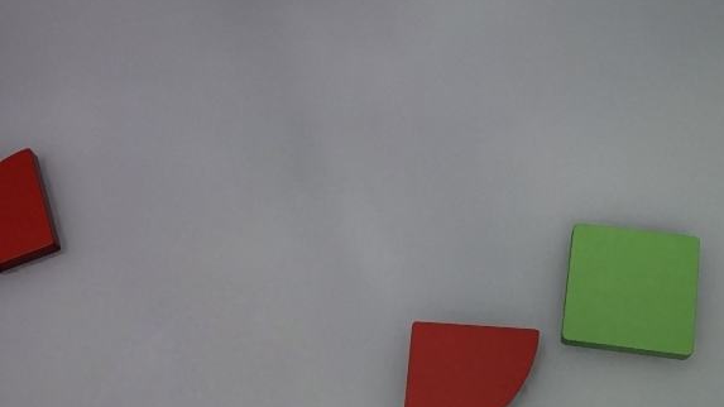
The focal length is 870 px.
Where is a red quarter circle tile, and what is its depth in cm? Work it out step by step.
Pixel: (450, 391)
Edges: (407, 384), (519, 393)
Span in the image = √((519 − 407)² + (393 − 384)²) = 112 px
True span ≈ 2.1 cm
Distance = focal length × true span ÷ span in the image = 870 × 2.1 ÷ 112 = 16.3 cm
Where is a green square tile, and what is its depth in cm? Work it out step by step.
Pixel: (602, 292)
Edges: (566, 284), (696, 298)
Span in the image = √((696 − 566)² + (298 − 284)²) = 131 px
True span ≈ 2.5 cm
Distance = focal length × true span ÷ span in the image = 870 × 2.5 ÷ 131 = 16.6 cm
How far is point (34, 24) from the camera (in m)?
0.207
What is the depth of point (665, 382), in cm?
16.9
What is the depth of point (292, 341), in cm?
17.7
